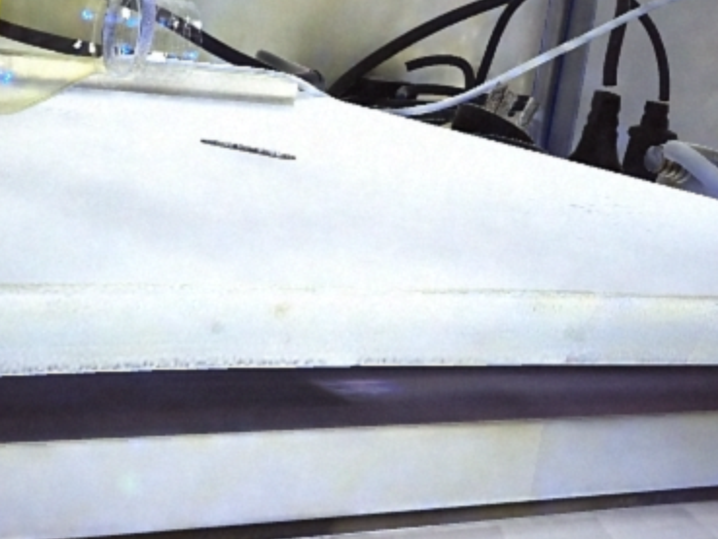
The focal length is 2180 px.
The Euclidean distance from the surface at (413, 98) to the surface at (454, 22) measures 44 millimeters.
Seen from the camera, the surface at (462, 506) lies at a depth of 494 millimeters.
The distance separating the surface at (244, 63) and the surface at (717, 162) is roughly 194 millimeters.
